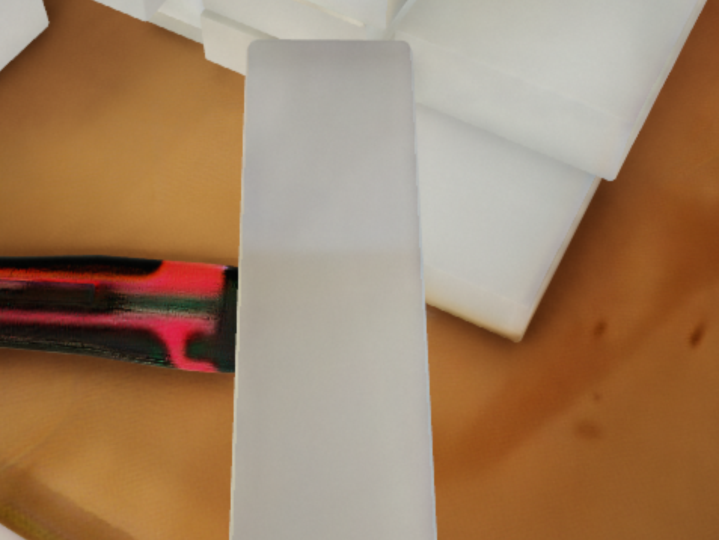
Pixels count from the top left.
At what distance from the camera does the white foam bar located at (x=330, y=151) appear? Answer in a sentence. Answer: Relative to the camera, the white foam bar located at (x=330, y=151) sits at a depth of 0.179 meters.
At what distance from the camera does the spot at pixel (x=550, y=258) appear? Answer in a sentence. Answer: Relative to the camera, the spot at pixel (x=550, y=258) sits at a depth of 0.376 meters.
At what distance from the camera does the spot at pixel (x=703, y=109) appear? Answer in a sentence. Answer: Relative to the camera, the spot at pixel (x=703, y=109) sits at a depth of 0.451 meters.
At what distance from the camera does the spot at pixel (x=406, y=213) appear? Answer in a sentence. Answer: Relative to the camera, the spot at pixel (x=406, y=213) sits at a depth of 0.174 meters.
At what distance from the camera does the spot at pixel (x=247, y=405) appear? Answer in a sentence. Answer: Relative to the camera, the spot at pixel (x=247, y=405) sits at a depth of 0.158 meters.
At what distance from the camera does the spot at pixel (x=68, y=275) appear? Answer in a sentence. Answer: Relative to the camera, the spot at pixel (x=68, y=275) sits at a depth of 0.378 meters.
